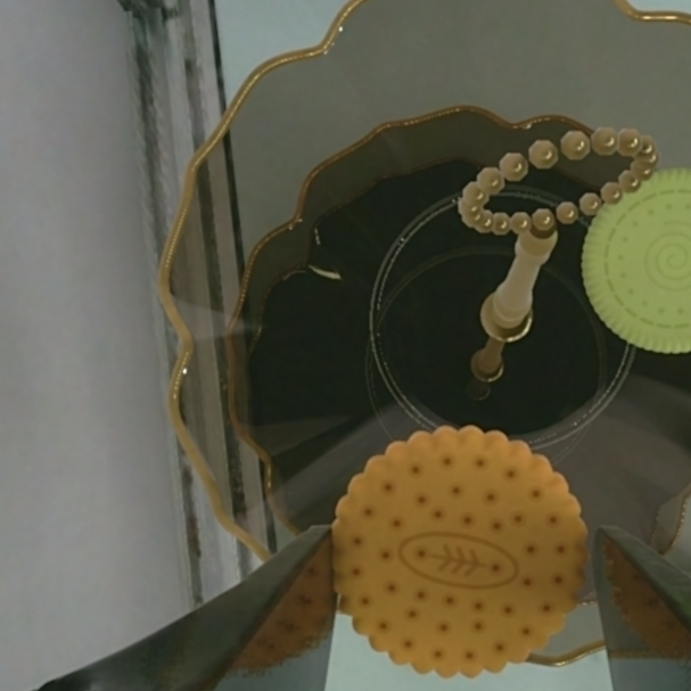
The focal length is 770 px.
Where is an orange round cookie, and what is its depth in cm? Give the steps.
Location: (484, 529)
Edge pixels: (332, 555), (586, 548)
Size in the image = sqrt((586 - 332)^2 + (555 - 548)^2) = 254 px
True size: about 4.7 cm
Distance from the camera = focal length * true size / size in the image = 770 * 4.7 / 254 = 14.2 cm
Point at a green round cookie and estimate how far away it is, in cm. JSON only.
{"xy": [688, 256], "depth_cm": 19.6}
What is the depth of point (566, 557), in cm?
14.3
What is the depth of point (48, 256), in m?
0.37
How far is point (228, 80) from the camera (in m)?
0.46
